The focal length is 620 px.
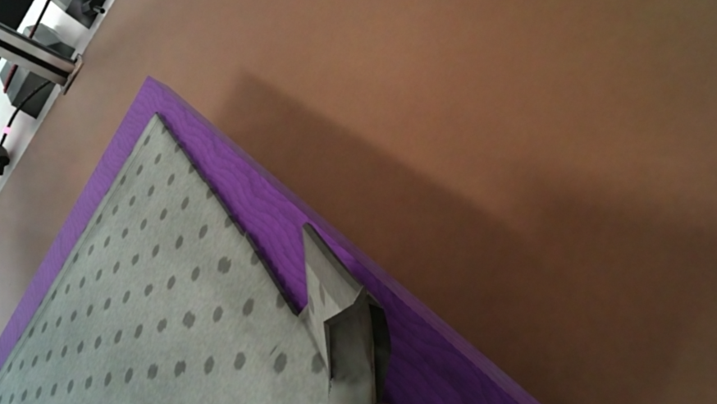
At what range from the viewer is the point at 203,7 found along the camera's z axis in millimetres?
726

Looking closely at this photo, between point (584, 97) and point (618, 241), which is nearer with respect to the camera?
point (618, 241)

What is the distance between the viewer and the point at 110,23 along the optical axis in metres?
0.992

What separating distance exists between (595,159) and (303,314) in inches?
6.00

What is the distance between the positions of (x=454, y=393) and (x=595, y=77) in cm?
18.0

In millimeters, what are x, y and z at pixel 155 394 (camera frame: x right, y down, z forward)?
(-107, 101, 332)

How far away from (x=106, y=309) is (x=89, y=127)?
0.525 meters

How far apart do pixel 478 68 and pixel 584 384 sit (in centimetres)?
19.1

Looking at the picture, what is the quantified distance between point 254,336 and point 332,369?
14.1 cm

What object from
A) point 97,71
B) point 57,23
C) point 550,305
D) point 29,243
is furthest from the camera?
point 57,23

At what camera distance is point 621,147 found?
281 millimetres

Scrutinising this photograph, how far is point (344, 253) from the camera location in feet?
0.894

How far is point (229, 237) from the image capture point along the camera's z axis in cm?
33.7

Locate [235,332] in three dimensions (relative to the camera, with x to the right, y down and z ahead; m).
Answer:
(-0.059, 0.062, 0.301)

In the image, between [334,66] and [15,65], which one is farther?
[15,65]

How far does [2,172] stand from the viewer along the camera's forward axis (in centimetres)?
112.0

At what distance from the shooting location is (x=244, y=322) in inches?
11.75

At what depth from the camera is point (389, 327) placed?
23.9 centimetres

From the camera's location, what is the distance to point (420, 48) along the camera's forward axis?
0.411 m

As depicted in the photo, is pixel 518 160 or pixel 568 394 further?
pixel 518 160

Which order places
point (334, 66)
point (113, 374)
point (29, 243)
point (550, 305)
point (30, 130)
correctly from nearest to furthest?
point (550, 305), point (113, 374), point (334, 66), point (29, 243), point (30, 130)

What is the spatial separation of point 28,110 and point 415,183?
975 mm

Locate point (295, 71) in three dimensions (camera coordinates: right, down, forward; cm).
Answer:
(-5.2, -10.9, 51.8)
